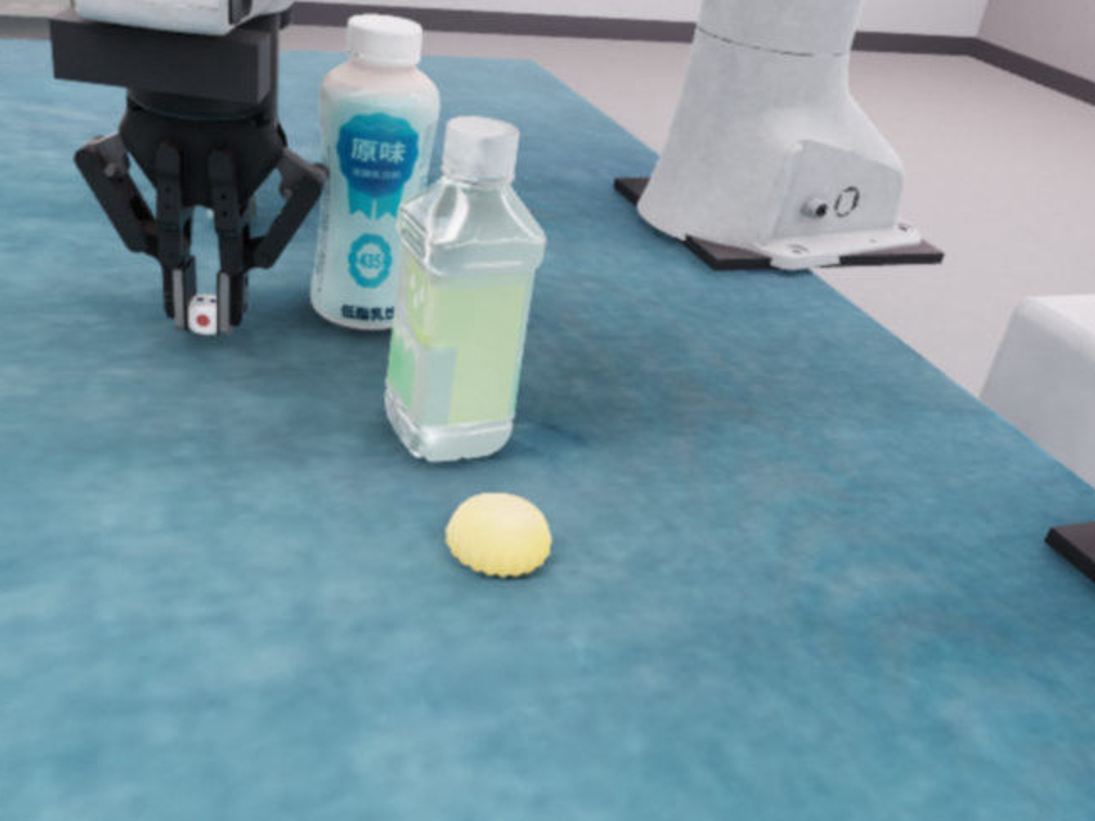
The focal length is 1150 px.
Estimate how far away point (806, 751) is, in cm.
43.0
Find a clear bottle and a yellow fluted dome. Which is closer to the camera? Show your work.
Clear bottle: at (449, 381), depth ≈ 54.1 cm
Yellow fluted dome: at (493, 545), depth ≈ 49.0 cm
Compare the depths: 49.0 < 54.1
Closer to the camera: yellow fluted dome
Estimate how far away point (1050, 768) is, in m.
0.437
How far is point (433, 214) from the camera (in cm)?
50.9
